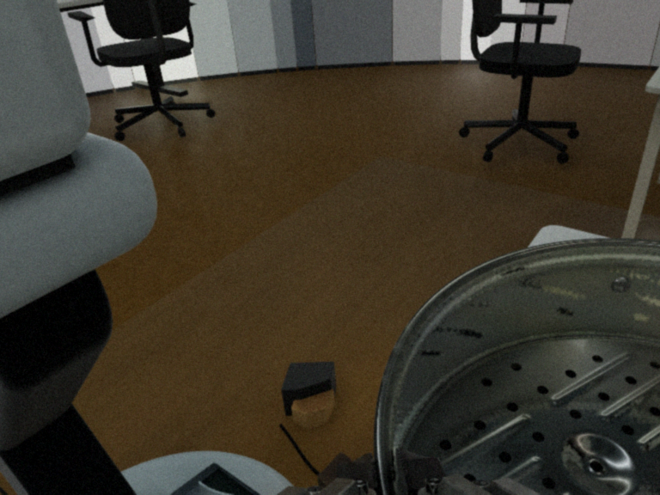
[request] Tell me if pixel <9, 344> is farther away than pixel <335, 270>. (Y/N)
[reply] N.
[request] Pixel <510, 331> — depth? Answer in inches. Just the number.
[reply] 13.5
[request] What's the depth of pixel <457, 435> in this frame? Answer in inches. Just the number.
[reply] 11.6
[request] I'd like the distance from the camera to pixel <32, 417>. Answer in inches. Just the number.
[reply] 25.4
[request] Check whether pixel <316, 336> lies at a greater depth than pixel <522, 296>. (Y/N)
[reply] Y.
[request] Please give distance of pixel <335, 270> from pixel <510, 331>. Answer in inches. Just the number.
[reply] 66.4
